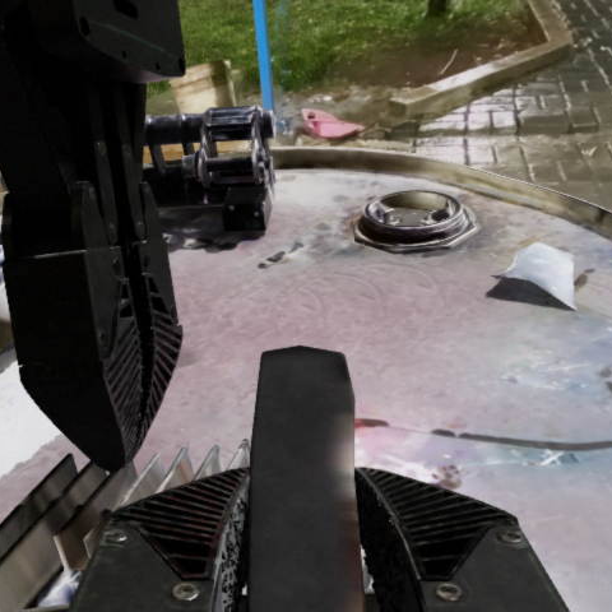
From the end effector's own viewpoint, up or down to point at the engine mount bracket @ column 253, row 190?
Up

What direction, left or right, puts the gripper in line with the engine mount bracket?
Left

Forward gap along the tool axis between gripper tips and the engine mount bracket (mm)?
Approximately 344 mm

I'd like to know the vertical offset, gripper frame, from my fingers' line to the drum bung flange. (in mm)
34 mm up

